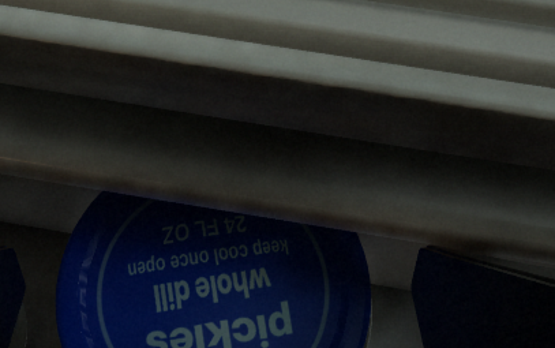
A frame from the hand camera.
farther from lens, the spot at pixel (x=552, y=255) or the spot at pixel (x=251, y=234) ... the spot at pixel (x=251, y=234)
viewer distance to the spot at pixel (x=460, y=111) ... 7.5 centimeters
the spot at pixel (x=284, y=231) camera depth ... 15.3 centimeters
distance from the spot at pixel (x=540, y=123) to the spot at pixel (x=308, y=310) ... 8.3 centimeters
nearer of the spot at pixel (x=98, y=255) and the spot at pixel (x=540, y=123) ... the spot at pixel (x=540, y=123)
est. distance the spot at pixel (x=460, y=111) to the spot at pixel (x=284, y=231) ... 8.2 centimeters
